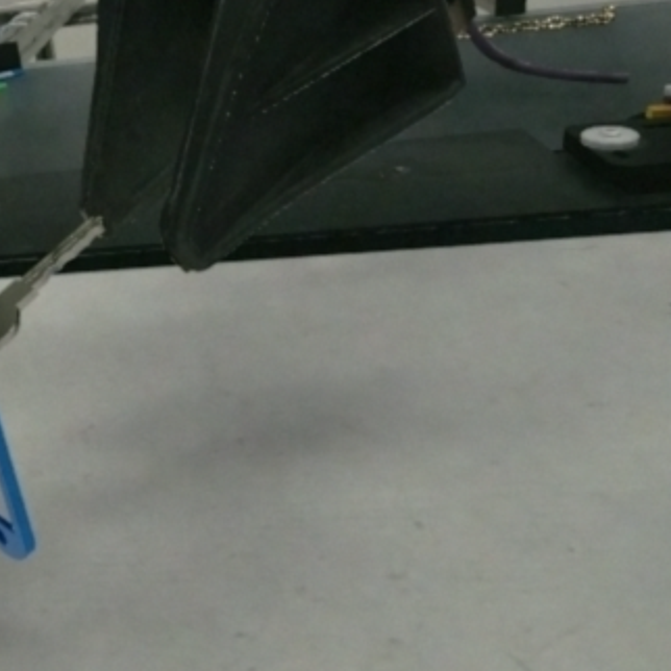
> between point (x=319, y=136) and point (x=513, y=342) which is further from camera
Point (x=513, y=342)
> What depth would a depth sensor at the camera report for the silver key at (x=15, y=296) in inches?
About 6.7 inches
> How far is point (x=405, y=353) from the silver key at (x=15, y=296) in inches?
About 6.6 inches
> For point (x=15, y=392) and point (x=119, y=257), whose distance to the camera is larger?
Point (x=119, y=257)
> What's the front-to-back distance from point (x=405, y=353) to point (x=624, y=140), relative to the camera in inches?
About 5.1 inches
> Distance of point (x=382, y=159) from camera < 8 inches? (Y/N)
N
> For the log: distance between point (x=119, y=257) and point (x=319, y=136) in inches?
About 8.8 inches
